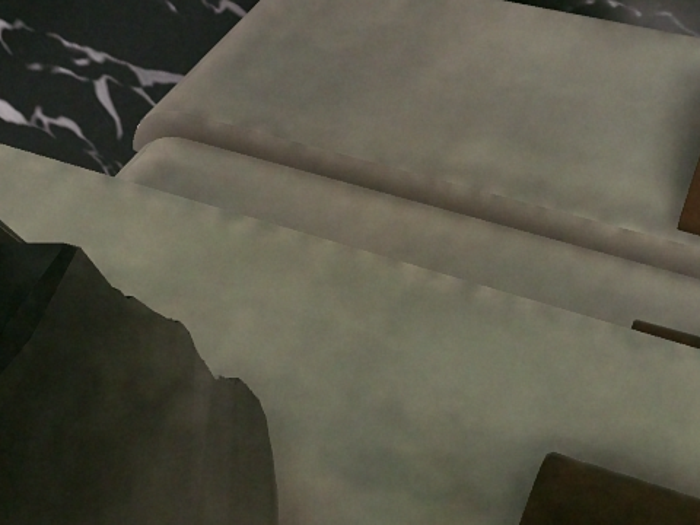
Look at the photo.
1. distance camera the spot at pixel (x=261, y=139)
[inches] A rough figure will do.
9 in.
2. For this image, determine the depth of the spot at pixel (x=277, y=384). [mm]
113 mm.
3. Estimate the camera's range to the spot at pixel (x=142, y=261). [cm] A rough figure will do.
13 cm.
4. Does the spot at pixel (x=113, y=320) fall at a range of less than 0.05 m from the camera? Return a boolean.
True
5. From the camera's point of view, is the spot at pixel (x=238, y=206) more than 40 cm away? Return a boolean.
False
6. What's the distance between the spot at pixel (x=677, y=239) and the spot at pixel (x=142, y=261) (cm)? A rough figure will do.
12 cm.
